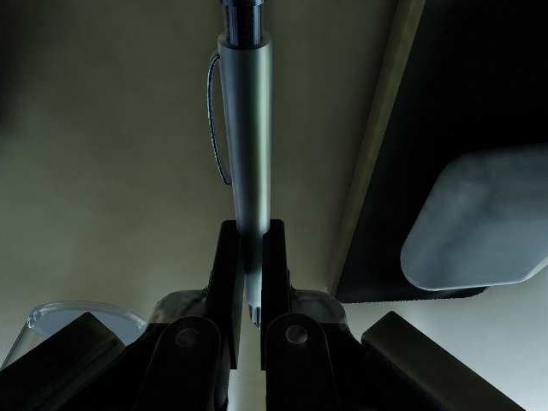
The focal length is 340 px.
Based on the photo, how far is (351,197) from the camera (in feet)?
0.39

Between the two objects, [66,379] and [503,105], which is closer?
[66,379]

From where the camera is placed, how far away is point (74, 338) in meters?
0.06

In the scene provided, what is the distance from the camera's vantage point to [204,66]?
0.09 metres

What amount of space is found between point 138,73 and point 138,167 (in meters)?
0.03

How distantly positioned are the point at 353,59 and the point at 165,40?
4.5 centimetres

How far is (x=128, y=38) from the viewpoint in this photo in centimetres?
7.9

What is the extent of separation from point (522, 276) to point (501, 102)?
0.189 ft

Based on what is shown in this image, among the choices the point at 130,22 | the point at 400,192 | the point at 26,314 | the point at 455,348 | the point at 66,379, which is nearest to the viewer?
the point at 66,379

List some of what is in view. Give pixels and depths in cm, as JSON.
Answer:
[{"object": "silver pen", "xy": [244, 108], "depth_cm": 6.4}]

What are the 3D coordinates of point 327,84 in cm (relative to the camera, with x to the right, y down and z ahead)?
(1.4, -3.2, 9.0)

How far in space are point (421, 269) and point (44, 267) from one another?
0.503 ft

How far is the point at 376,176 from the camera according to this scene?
0.340ft

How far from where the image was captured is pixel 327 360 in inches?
2.45

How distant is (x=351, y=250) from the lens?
0.13 metres

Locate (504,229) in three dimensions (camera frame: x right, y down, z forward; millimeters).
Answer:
(59, 6, 89)

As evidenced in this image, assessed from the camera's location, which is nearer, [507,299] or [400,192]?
[400,192]

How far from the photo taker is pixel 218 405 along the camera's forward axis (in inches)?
2.91
